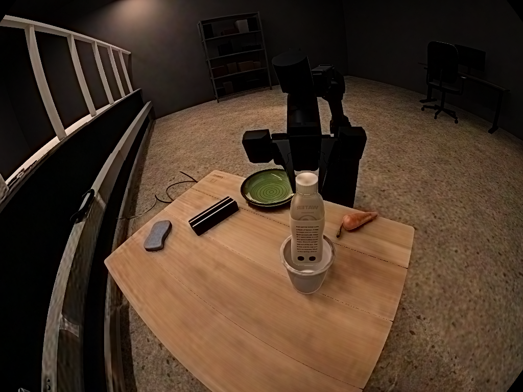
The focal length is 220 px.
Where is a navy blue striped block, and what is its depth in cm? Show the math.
Location: (220, 211)
Edge pixels: (192, 229), (235, 201)
Size in pixels = √((235 - 192)² + (229 - 201)²) = 51 px
Real size ≈ 15.9 cm
Depth = focal length · real size / size in pixels = 220 · 15.9 / 51 = 68.6 cm
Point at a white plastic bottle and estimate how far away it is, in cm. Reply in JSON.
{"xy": [307, 214], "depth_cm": 29.8}
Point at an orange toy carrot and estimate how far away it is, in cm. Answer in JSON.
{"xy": [348, 222], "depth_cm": 53.6}
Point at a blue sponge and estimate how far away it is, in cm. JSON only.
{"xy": [152, 240], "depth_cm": 61.3}
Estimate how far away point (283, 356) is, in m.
0.336
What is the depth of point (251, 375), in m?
0.310
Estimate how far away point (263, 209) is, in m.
0.682
